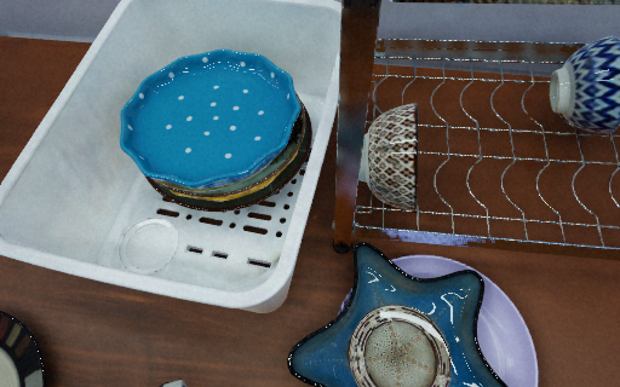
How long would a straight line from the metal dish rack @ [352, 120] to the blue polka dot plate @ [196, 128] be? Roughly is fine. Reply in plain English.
That's roughly 9 inches.
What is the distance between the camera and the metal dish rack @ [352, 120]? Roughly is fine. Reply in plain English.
The metal dish rack @ [352, 120] sits about 11 inches away.
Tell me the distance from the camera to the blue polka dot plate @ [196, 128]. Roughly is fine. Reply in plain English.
17 inches or so.
